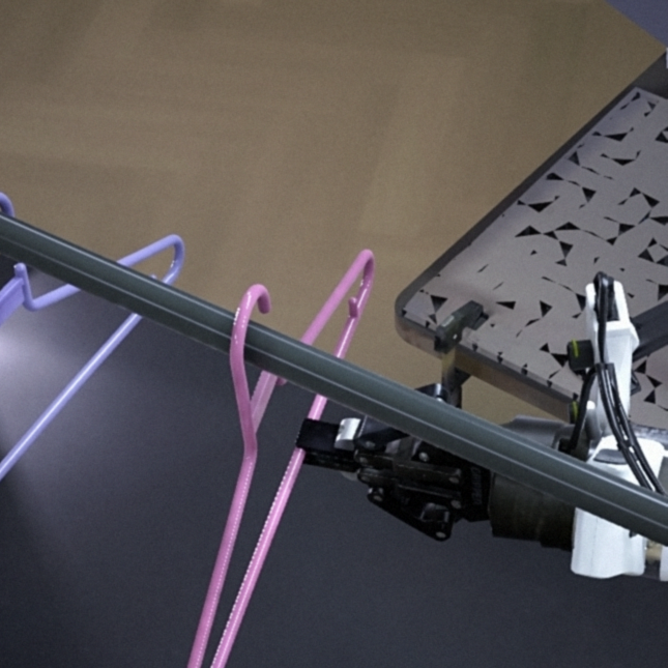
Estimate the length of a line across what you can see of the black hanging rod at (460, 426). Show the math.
Real size ≈ 2.2 cm
Endpoints: (449, 452), (467, 412)
Size in the image = √((467 - 449)² + (452 - 412)²) = 44 px
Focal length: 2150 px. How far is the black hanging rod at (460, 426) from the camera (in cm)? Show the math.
Depth = focal length × real size / size in the image = 2150 × 2.2 / 44 = 107.5 cm
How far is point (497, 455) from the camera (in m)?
1.085
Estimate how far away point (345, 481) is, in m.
2.107
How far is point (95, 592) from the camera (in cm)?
202.1
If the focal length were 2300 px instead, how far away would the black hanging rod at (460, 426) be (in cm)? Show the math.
Depth = focal length × real size / size in the image = 2300 × 2.2 / 44 = 115.0 cm
